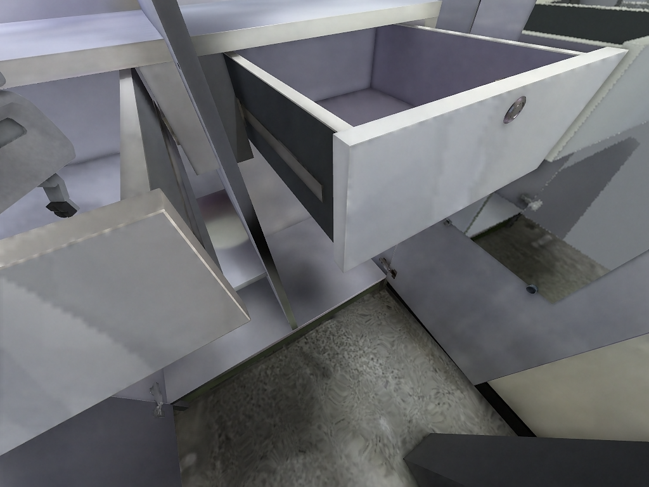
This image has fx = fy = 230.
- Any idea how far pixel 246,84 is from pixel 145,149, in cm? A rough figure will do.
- 22 cm
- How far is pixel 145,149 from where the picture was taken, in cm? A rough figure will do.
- 19 cm
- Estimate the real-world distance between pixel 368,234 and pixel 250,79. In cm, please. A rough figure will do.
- 27 cm
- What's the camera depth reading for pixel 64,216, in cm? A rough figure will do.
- 27 cm
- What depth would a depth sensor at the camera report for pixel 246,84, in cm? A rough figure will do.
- 34 cm
